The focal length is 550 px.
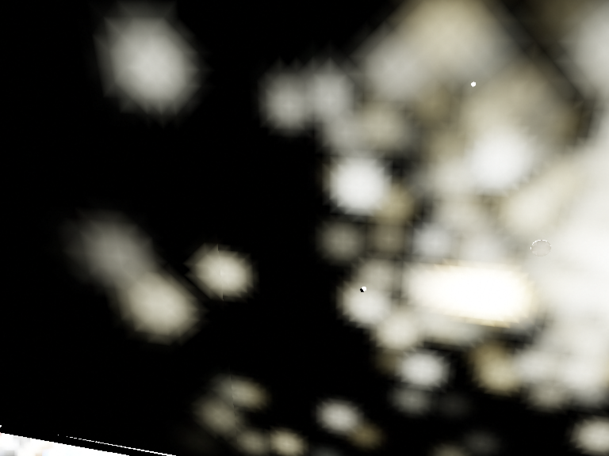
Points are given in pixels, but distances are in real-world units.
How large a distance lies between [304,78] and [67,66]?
25.35 inches

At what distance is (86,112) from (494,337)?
130.6 centimetres

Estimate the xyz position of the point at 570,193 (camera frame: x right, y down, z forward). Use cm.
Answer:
(64.6, -8.4, 133.9)

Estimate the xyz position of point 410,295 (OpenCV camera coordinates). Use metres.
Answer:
(0.300, 0.192, 1.566)

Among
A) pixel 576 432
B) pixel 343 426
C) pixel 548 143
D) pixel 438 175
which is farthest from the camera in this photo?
pixel 343 426

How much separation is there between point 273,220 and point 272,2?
0.569 meters

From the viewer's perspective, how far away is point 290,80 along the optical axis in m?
1.359

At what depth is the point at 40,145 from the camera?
5.251ft

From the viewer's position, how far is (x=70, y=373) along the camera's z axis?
6.638ft

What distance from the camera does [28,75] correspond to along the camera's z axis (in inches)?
59.30

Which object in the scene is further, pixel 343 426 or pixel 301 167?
pixel 343 426

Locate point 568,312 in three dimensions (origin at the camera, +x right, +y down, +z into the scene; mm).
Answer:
(711, 227, 1484)

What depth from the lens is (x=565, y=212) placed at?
1.363m

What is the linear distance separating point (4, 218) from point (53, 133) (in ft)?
1.266

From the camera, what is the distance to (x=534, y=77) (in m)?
1.240

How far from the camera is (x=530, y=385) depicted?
5.304 feet

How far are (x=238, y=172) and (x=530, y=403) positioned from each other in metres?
1.097

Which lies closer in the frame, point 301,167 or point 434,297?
point 301,167

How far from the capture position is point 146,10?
4.452 feet

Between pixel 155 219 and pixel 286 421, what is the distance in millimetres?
833

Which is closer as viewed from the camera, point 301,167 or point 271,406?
point 301,167

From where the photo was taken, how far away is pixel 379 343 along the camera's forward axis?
1.664 metres

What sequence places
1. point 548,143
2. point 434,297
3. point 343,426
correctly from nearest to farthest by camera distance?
1. point 548,143
2. point 434,297
3. point 343,426
